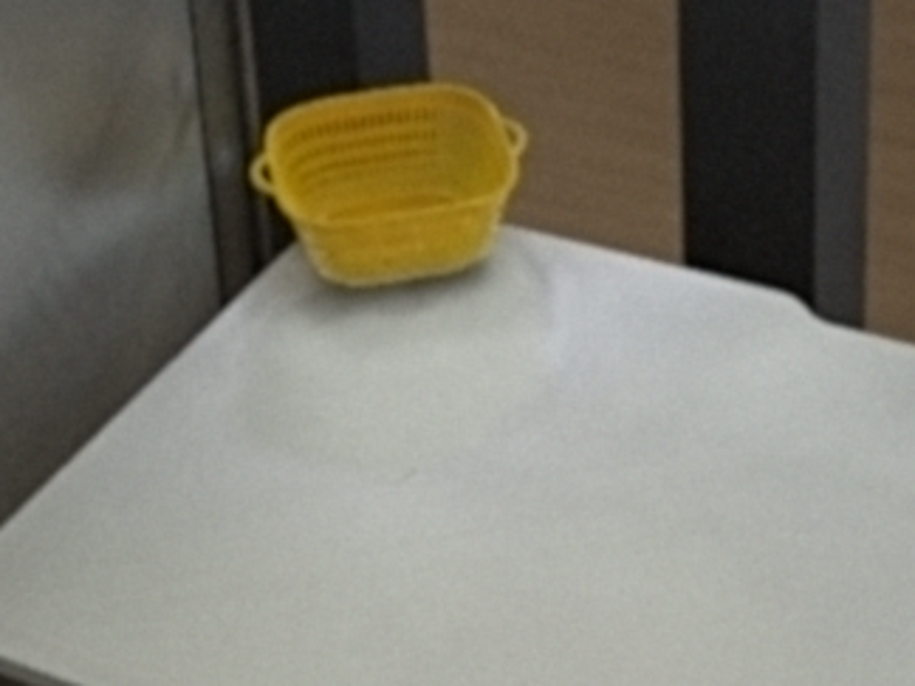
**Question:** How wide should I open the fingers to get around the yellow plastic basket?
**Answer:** Just about 0.20 metres.

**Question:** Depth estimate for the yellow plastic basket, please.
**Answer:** About 2.01 metres.

